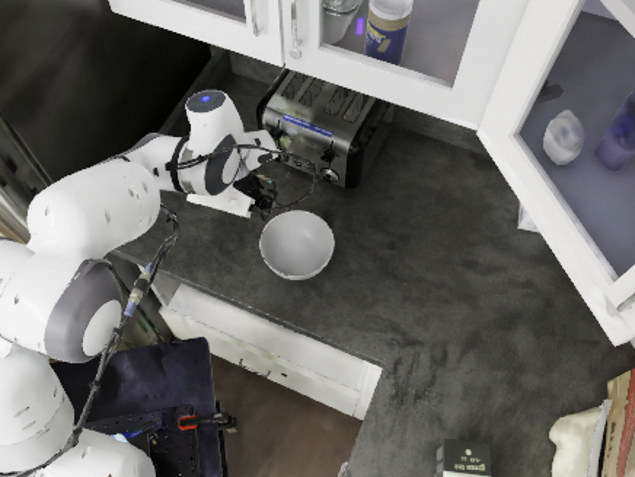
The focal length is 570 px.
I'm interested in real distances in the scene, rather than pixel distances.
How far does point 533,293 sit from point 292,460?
3.497 ft

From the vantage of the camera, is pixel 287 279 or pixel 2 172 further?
pixel 287 279

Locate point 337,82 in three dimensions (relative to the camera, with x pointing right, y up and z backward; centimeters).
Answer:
(3.4, 27.3, -99.0)

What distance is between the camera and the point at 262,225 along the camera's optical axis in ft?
4.545

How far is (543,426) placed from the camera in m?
1.170

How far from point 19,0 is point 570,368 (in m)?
1.254

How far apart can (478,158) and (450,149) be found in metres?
0.074

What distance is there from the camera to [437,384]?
120.7 centimetres

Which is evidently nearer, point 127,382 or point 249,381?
point 127,382

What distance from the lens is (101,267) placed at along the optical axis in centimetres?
65.4

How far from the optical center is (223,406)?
6.644 ft

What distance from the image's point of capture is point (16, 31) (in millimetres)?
903

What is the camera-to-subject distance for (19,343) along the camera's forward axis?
2.088ft

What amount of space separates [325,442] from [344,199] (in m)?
0.973

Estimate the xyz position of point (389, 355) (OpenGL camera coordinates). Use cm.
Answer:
(15.5, -25.2, -123.6)

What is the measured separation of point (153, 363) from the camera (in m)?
1.298

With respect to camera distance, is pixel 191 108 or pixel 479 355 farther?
pixel 479 355

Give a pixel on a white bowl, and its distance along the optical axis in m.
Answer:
[308, 242], 1.360 m
